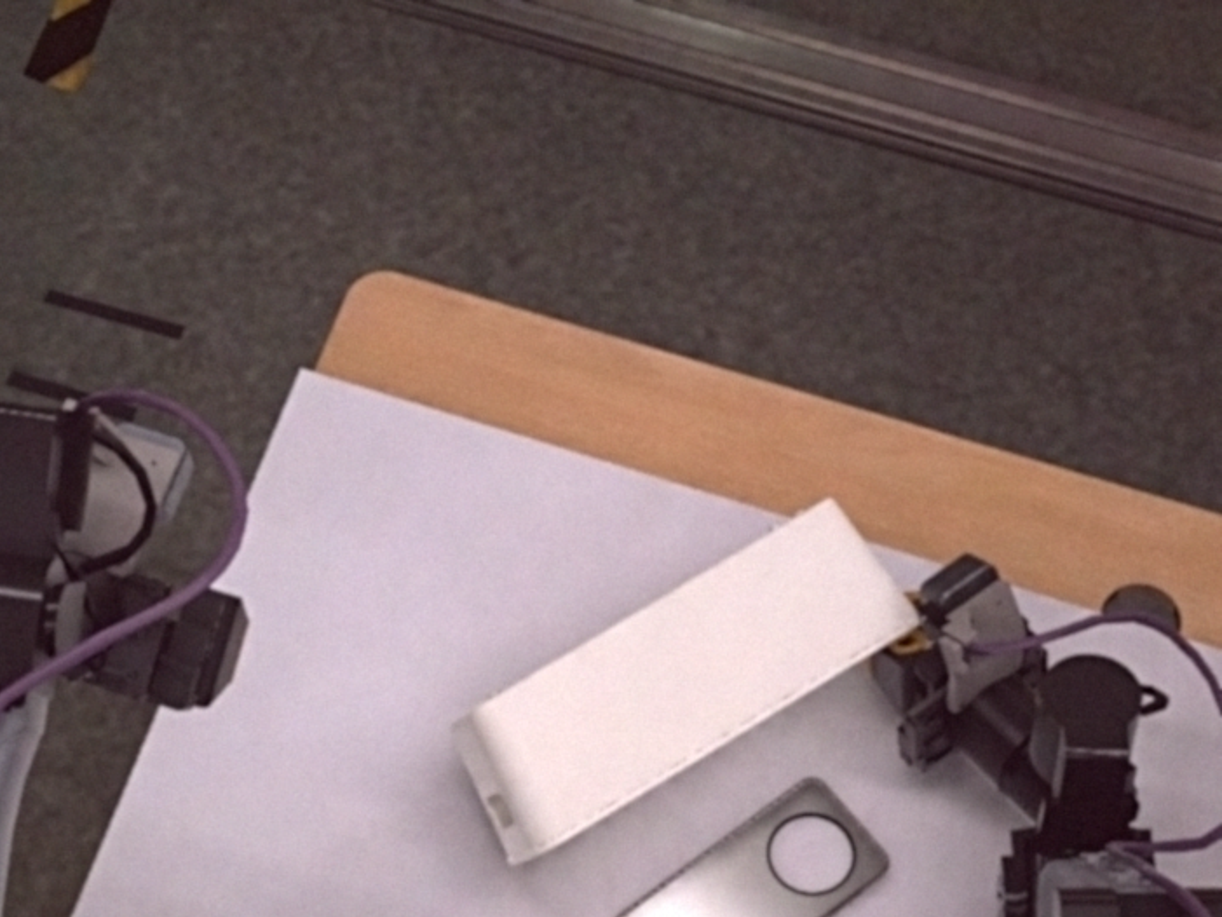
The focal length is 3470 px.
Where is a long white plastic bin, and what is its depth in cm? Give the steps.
Position in the image: (776, 623)
Opposite edges: (481, 795), (876, 558)
Size in the image = √((876 - 481)² + (795 - 558)²) = 461 px
Physical size ≈ 27.2 cm
Distance = focal length · physical size / size in the image = 3470 · 27.2 / 461 = 204.7 cm
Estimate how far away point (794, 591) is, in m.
2.032
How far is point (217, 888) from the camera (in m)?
2.097
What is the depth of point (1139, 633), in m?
2.123
